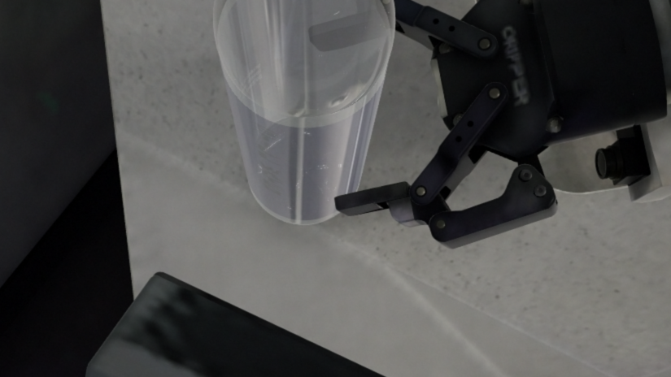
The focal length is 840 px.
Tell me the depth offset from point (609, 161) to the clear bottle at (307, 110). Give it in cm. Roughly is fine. -12
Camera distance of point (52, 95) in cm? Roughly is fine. 104
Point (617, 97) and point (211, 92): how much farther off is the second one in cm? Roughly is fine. 19
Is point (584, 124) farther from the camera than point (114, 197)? No
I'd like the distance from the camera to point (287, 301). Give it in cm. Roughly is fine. 52
